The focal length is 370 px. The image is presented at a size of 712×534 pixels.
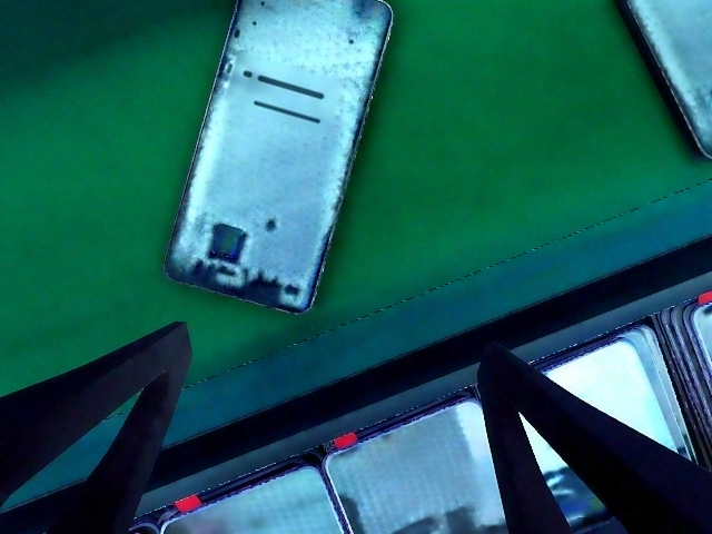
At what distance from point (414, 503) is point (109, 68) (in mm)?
257

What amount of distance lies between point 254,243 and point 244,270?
0.048ft

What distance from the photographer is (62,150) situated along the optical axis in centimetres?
19.1

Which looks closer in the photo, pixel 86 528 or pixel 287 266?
pixel 86 528

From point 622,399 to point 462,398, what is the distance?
0.072m

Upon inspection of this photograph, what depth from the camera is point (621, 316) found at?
163 mm

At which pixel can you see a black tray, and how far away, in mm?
(685, 264), 178 mm

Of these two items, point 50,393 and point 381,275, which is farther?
point 381,275

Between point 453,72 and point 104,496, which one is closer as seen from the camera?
point 104,496

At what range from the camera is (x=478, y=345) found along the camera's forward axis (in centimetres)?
17.6

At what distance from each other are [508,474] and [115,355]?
0.098m

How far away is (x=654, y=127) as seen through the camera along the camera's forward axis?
19.9cm

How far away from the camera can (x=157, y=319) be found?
7.59 inches

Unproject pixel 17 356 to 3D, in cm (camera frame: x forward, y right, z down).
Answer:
(19.1, -17.3, 4.6)

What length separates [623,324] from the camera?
0.164m

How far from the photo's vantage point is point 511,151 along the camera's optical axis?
19.7cm

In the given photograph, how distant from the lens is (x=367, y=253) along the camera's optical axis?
196 millimetres

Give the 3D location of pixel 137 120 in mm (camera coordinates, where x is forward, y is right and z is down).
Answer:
(192, -112, -75)
